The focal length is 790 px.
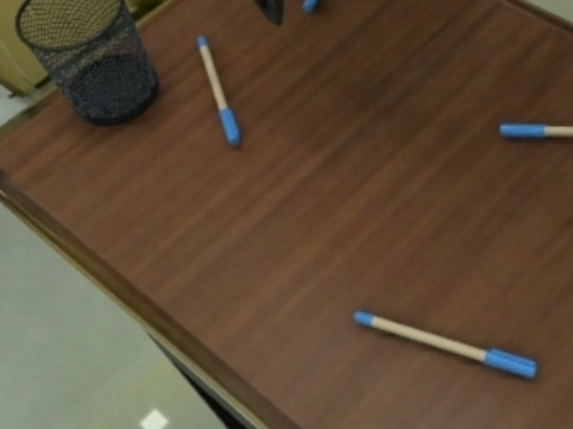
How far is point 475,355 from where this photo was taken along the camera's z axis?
1.781ft

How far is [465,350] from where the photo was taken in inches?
21.50

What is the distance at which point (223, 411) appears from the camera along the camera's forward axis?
1265mm

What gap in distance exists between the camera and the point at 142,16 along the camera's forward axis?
2.04 meters

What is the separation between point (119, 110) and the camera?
30.47 inches

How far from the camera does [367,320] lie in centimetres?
57.9

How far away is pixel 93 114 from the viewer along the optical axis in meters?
0.76

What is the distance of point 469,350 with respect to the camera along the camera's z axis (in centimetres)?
54.5
